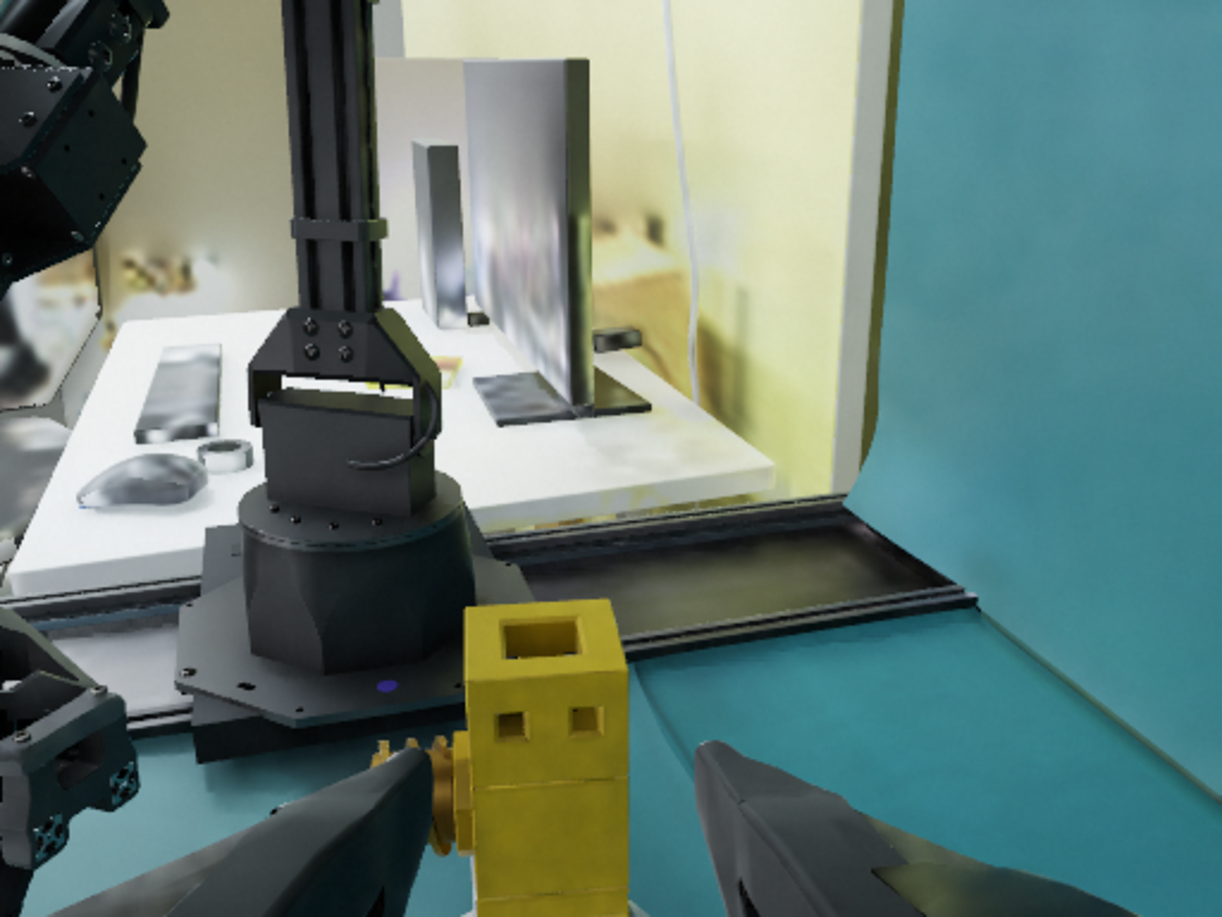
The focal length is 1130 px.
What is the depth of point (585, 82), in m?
1.03
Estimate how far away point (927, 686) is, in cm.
65.6
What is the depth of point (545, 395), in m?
1.28
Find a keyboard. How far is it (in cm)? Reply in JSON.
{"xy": [196, 404], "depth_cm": 123.5}
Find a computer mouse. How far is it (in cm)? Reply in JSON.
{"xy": [189, 481], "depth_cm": 98.9}
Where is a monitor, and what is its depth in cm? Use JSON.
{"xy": [511, 273], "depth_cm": 132.7}
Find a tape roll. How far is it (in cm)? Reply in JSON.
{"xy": [235, 454], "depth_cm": 107.1}
